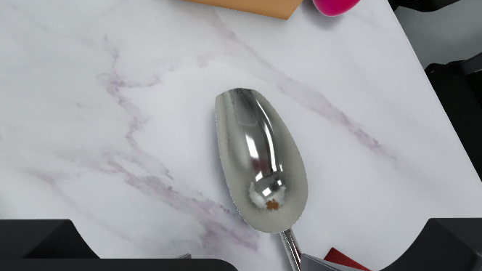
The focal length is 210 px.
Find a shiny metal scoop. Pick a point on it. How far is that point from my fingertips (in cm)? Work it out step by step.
Where the fingertips would meet: pixel (245, 259), depth ≈ 14.5 cm
Shiny metal scoop: pixel (253, 171), depth ≈ 30.1 cm
Ahead = object depth − fingertip depth = 30.1 − 14.5 = 15.6 cm
Right of the fingertips ≈ 1.7 cm
Down from the fingertips ≈ -3.6 cm
Distance = √(ahead² + right² + down²) = √(15.6² + 1.7² + (-3.6)²) = 16.1 cm
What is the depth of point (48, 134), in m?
0.25
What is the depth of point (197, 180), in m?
0.29
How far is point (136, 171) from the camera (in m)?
0.27
